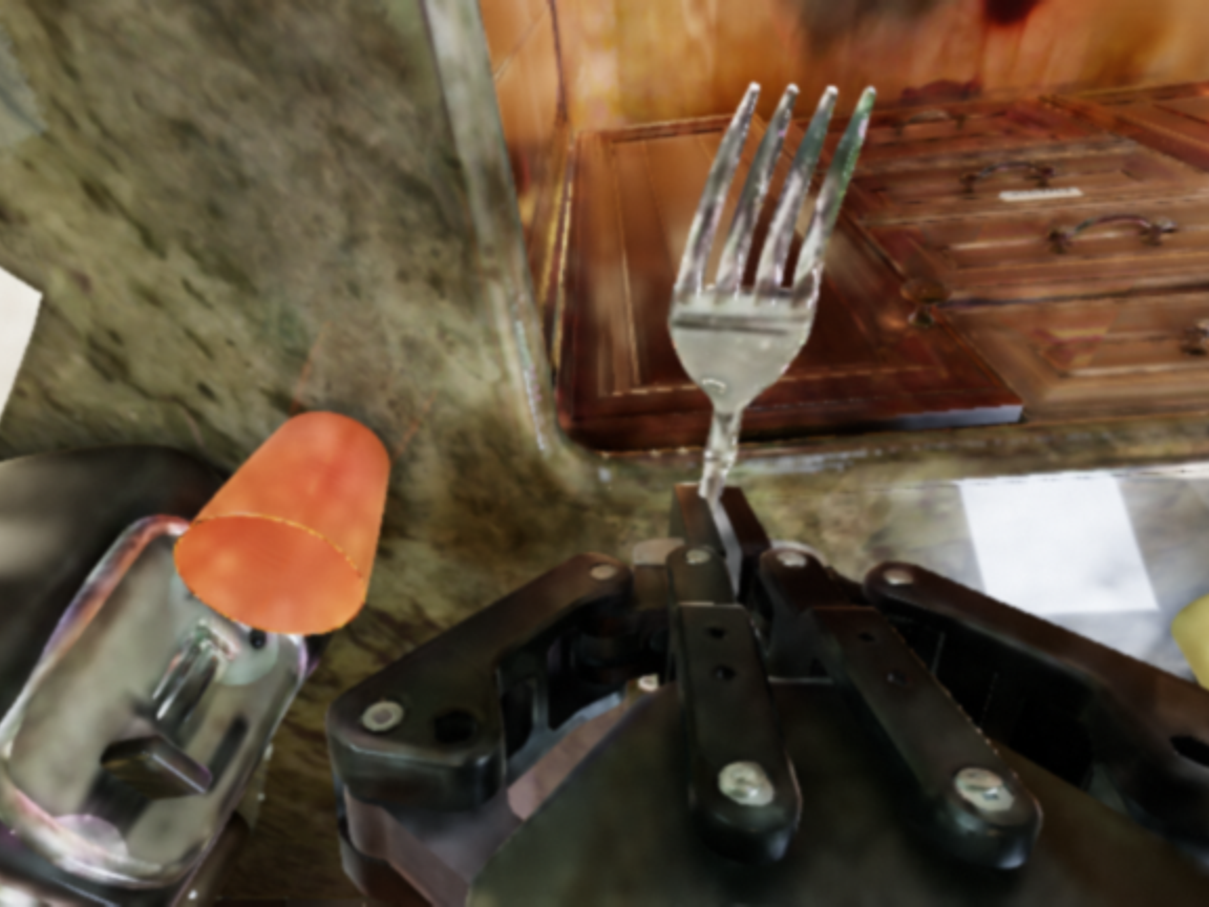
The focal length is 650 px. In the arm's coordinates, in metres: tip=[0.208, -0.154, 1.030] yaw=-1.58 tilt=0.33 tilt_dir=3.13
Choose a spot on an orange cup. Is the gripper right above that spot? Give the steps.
Orange cup: pixel (317, 486)
Going straight down, the gripper lands at: (616, 31)
Offset right in the picture ≈ -0.141 m
Offset up in the picture ≈ -0.060 m
Picture right, in the arm's axes = (cos(yaw), sin(yaw)) = (cos(-1.58), sin(-1.58)) = (-0.009, -1.000)
Picture up, in the arm's axes = (-sin(yaw), cos(yaw)) = (1.000, -0.009)
Move = offset right * picture right + offset up * picture up = -0.141 * (-0.009, -1.000) + (-0.060) * (1.000, -0.009) = (-0.059, 0.142) m
Goal = tip + move = (0.208, -0.154) + (-0.059, 0.142) = (0.149, -0.012) m
Length of the move = sqrt((-0.059)^2 + 0.142^2) = 0.154 m
Lined up (within 0.02 m)? 0.154 >= 0.02, so no
